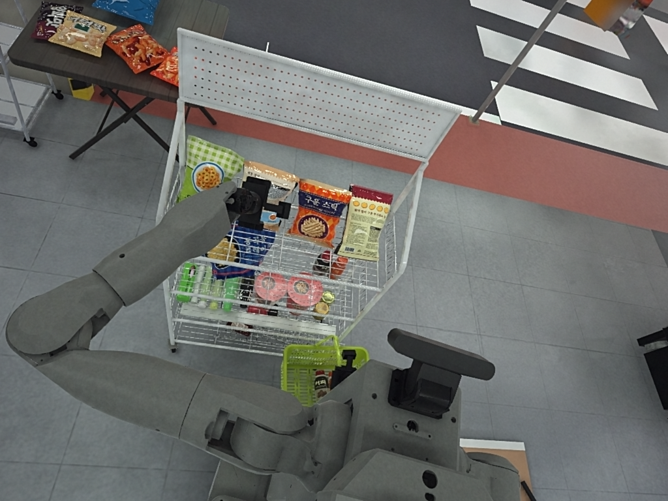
the orange snack bag located at (x=326, y=210) z-depth:
1.30 m.
estimated depth of the green basket located at (x=361, y=350):
1.69 m.
dist the green basket located at (x=361, y=350) to the orange snack bag located at (x=326, y=210):
0.67 m.
farther from viewpoint the rolling rack located at (x=21, y=101) vs the surface at (x=212, y=214):
The rolling rack located at (x=21, y=101).
the snack rack located at (x=194, y=38) camera distance:
0.92 m.
the surface at (x=45, y=408) distance to camera:
1.70 m.
measured depth of the surface at (x=111, y=149):
2.39 m.
more distant of the surface at (x=102, y=413) / the surface at (x=137, y=263):
The surface at (x=102, y=413).
